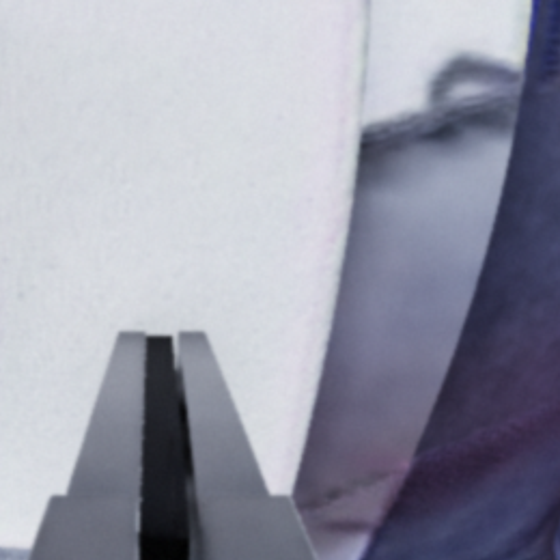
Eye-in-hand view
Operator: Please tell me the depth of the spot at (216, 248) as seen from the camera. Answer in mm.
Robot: Estimated at 74 mm.
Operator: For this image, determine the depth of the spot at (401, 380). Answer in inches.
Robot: Its depth is about 4.3 in.
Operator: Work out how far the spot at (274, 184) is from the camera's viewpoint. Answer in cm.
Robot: About 7.2 cm from the camera.
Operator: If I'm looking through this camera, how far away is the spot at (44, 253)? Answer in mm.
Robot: Maybe 68 mm.
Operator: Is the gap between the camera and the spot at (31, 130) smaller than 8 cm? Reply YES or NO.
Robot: YES
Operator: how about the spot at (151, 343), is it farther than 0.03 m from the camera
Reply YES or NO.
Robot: YES
